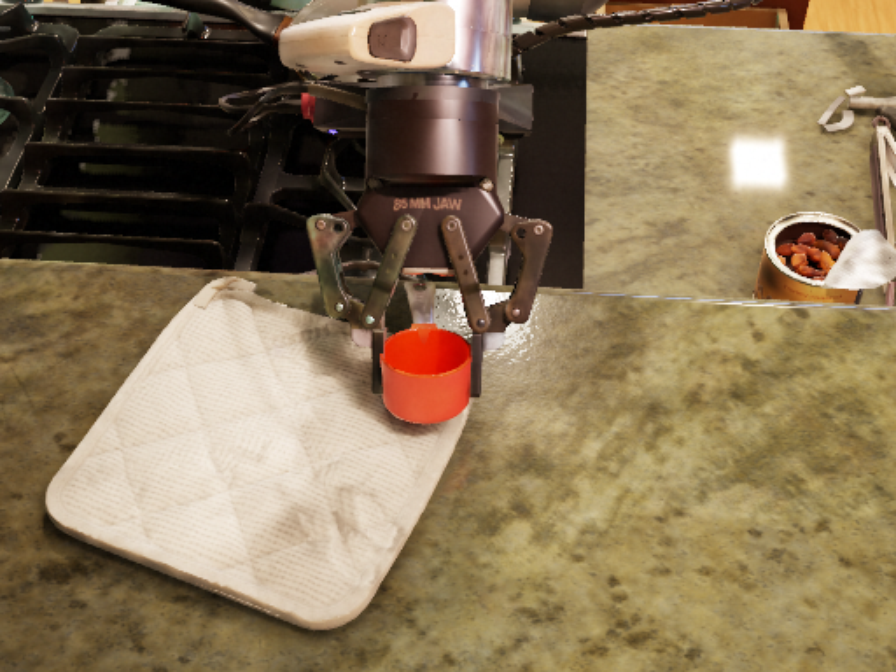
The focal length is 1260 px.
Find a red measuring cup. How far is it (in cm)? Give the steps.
Position in the image: (422, 356)
Opposite edges: (385, 352), (470, 352)
Size in pixels = 470 - 385 = 85 px
Actual size ≈ 5.0 cm
Distance from the camera = focal length · actual size / size in pixels = 1260 · 5.0 / 85 = 74.1 cm
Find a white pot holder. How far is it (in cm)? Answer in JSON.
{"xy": [217, 408], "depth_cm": 74.7}
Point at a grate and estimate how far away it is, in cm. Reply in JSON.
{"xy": [125, 153], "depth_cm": 111.6}
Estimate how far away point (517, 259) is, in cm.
109.2
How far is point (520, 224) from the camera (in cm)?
70.8
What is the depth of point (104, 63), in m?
1.292
